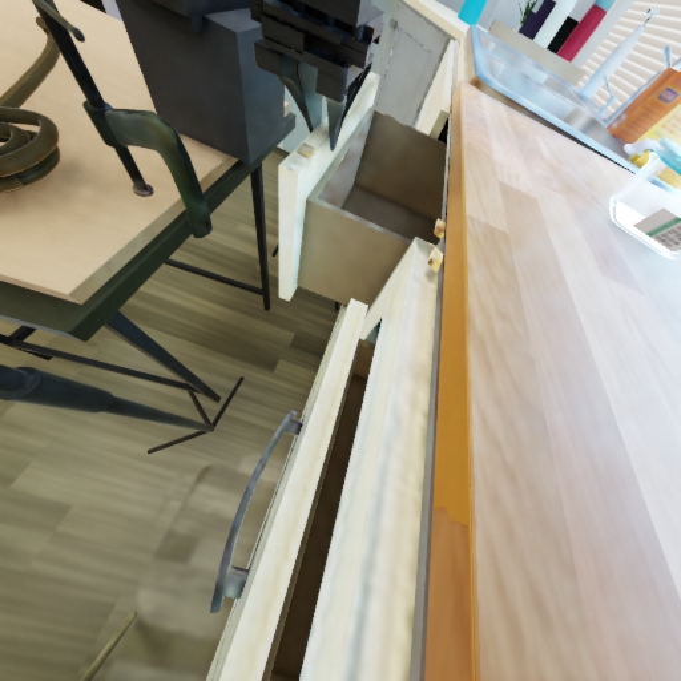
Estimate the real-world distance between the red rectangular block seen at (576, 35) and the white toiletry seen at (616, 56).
About 17.2 in.
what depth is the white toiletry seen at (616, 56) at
About 28.7 in.
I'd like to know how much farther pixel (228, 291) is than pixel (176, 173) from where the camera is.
About 34.3 in.
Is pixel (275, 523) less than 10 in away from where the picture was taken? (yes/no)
Yes.
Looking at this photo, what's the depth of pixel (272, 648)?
About 4.5 in.
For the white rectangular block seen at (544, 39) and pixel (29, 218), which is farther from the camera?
The white rectangular block seen at (544, 39).
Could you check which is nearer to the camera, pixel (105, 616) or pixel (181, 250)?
Pixel (105, 616).
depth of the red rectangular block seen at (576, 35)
About 36.9 in.
